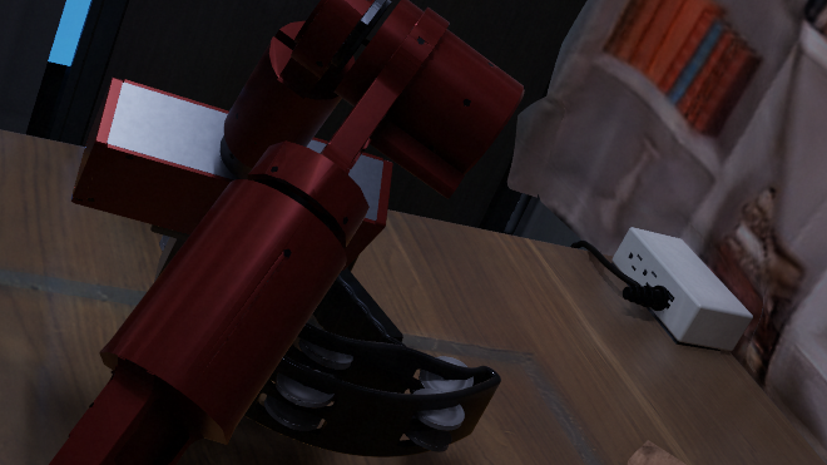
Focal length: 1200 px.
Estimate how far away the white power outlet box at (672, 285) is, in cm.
120.0
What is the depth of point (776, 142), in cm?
117.2
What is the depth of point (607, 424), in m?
0.960
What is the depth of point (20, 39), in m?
2.066
